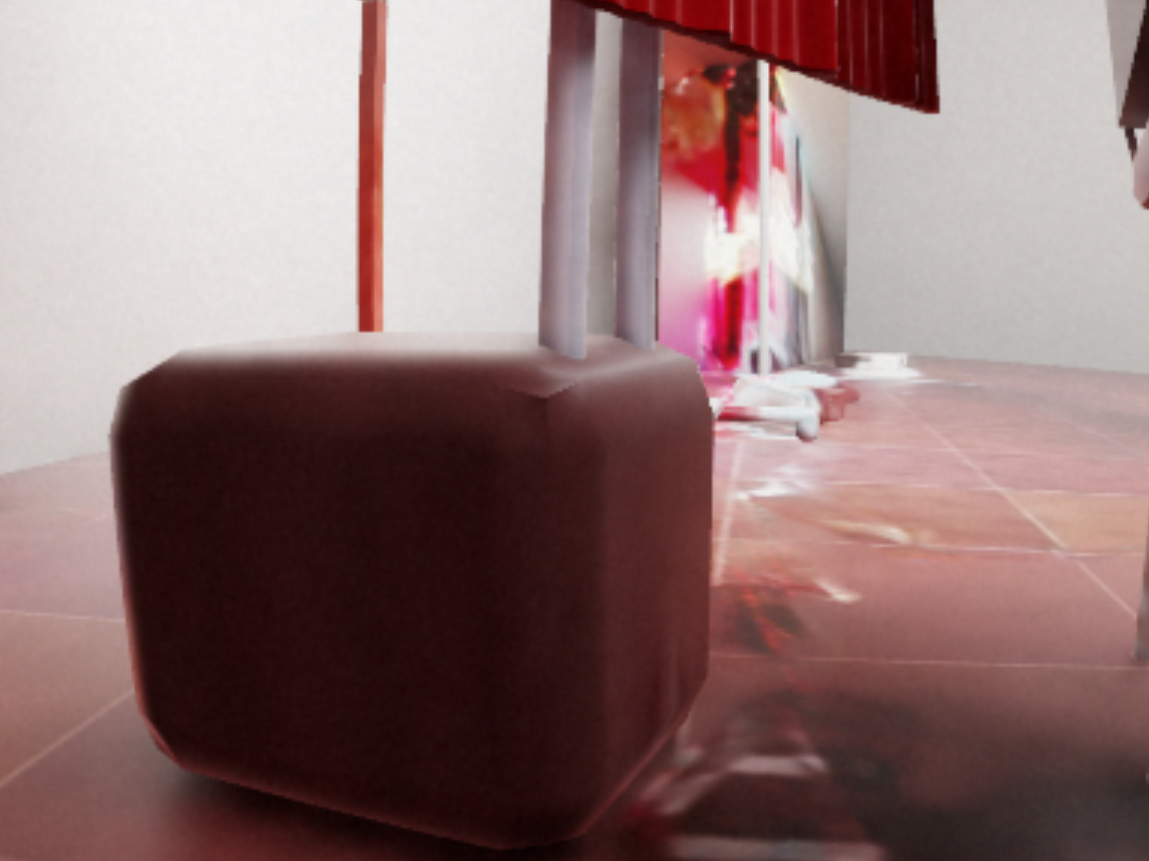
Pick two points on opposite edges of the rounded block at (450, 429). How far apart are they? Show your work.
Actual size ≈ 32.9 cm
Endpoints: (110, 463), (711, 403)
Size in the image = sqrt((711 - 110)^2 + (463 - 403)^2) = 604 px
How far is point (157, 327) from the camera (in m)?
1.959
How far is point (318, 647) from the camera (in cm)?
50.8
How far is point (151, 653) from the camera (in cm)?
55.1
